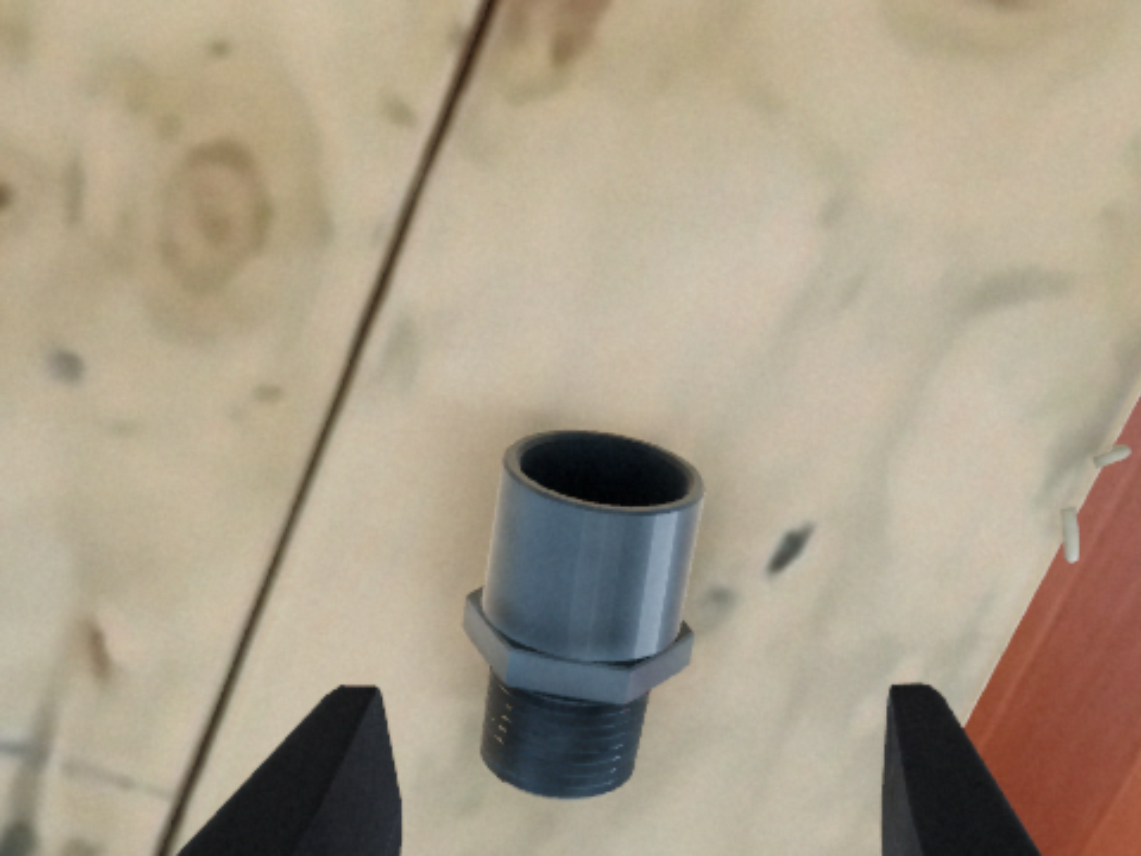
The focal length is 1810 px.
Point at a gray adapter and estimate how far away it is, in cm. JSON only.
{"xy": [609, 500], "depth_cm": 23.8}
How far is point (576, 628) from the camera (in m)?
0.22
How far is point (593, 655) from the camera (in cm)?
22.0
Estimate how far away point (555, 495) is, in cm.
21.4
